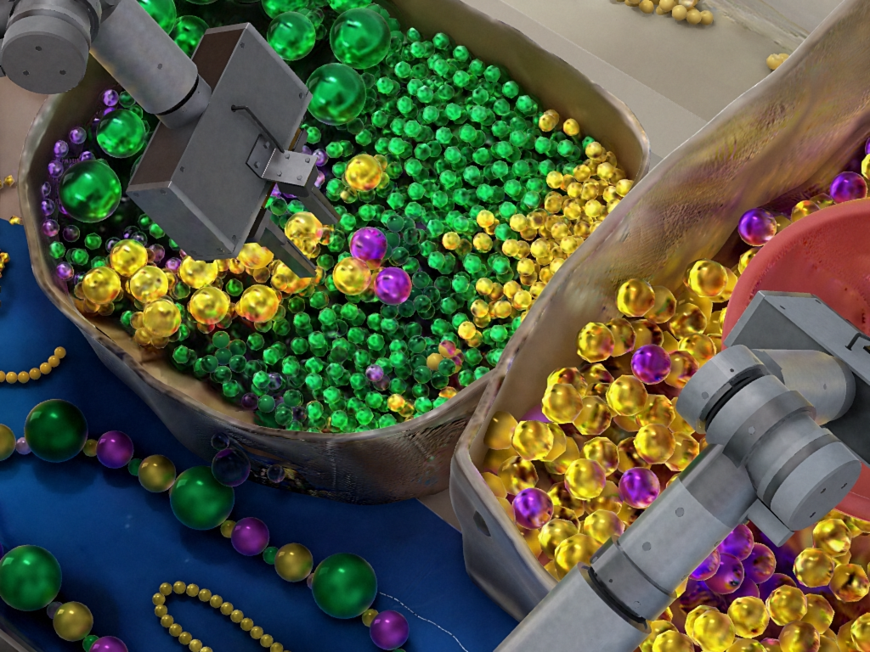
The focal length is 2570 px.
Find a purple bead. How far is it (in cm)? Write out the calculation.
Location: (390, 289)
Edge pixels: (373, 286), (412, 286)
Size in the image = 412 - 373 = 39 px
Physical size ~ 3.0 cm
Depth = focal length * physical size / size in the image = 2570 * 3.0 / 39 = 197.7 cm
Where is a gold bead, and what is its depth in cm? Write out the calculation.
Location: (142, 280)
Edge pixels: (130, 289), (166, 277)
Size in the image = sqrt((166 - 130)**2 + (289 - 277)**2) = 38 px
Physical size ~ 2.9 cm
Depth = focal length * physical size / size in the image = 2570 * 2.9 / 38 = 196.1 cm
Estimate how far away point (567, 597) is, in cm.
150.0
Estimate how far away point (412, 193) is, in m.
2.042
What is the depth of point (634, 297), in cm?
190.1
